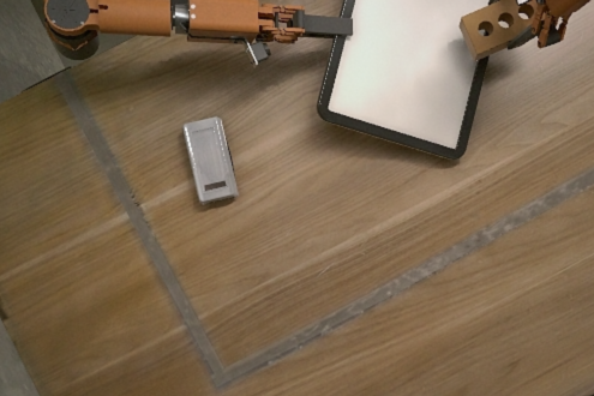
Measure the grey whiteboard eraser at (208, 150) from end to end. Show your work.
Physical span ≈ 11.1 cm
Endpoints: (201, 120), (220, 200)
Span in the image = sqrt((220 - 201)^2 + (200 - 120)^2) = 82 px
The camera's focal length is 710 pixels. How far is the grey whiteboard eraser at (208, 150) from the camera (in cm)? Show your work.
Depth = focal length * physical span / span in the image = 710 * 11.1 / 82 = 96.1 cm
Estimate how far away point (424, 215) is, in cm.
99.7
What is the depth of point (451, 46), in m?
0.974
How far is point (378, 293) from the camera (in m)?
0.991
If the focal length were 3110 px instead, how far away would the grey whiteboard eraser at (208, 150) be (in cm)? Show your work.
Depth = focal length * physical span / span in the image = 3110 * 11.1 / 82 = 421.0 cm
